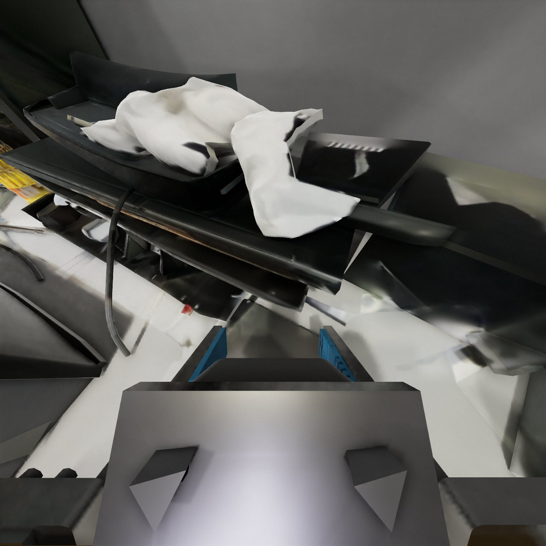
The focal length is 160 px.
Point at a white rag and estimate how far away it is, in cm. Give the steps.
Position in the image: (195, 131)
Endpoints: (162, 163), (183, 85)
Size in pixels = √((183 − 162)² + (163 − 85)²) = 81 px
Real size ≈ 5.9 cm
Depth = focal length × real size ÷ size in pixels = 160 × 5.9 ÷ 81 = 11.7 cm
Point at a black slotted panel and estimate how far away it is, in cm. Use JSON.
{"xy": [378, 175], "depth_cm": 12.2}
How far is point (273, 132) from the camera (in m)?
0.11
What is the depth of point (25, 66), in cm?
19.7
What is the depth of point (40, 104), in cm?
20.6
